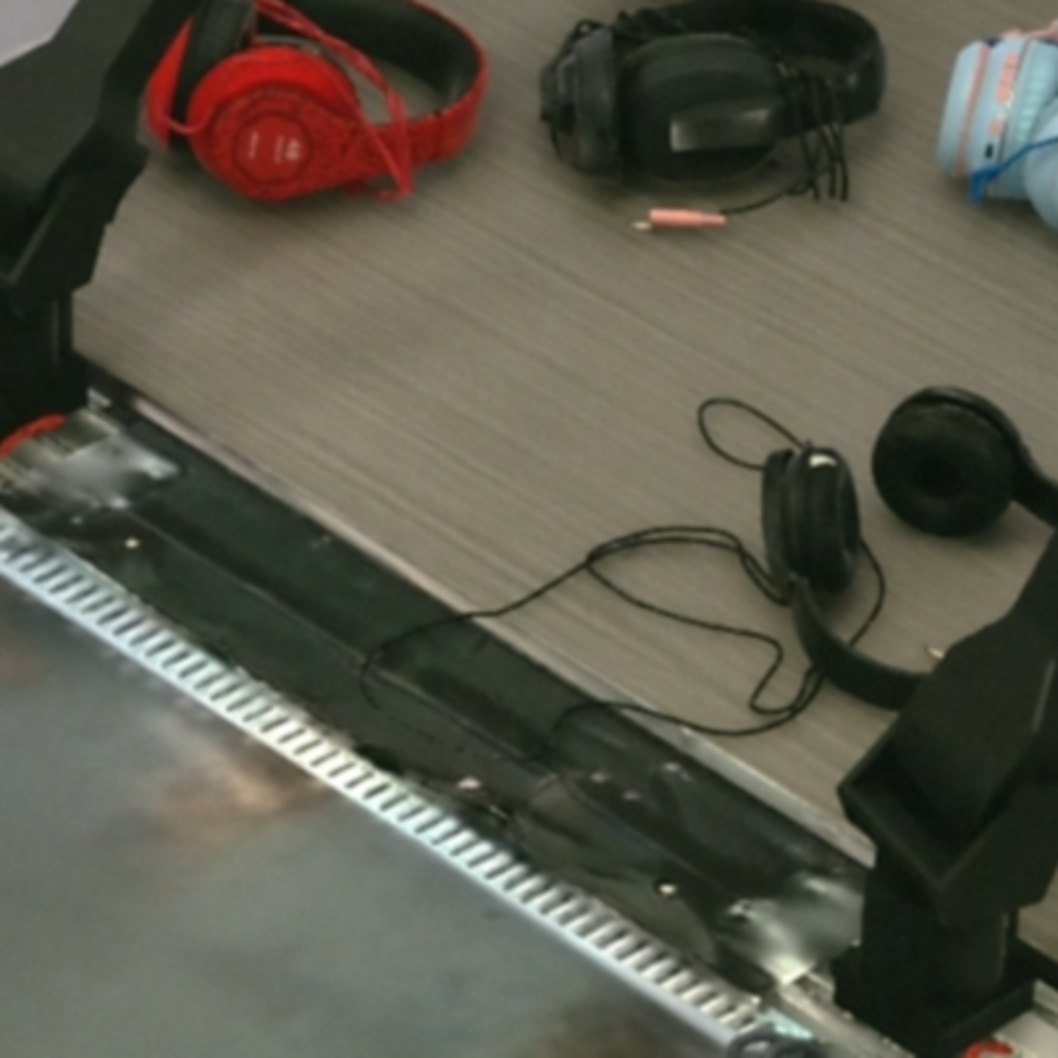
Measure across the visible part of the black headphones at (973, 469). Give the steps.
Actual size ≈ 6.9 cm
Edges: (913, 530), (1015, 428)
Apparent size = √((1015 - 913)² + (530 - 428)²) = 144 px
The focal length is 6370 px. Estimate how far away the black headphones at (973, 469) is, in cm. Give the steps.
Distance from the camera = focal length × actual size / apparent size = 6370 × 6.9 / 144 = 305.2 cm
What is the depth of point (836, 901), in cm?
274.9
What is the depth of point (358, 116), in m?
3.188
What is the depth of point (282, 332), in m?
3.128
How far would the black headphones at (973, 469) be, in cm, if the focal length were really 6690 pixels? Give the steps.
Distance from the camera = focal length × actual size / apparent size = 6690 × 6.9 / 144 = 320.6 cm
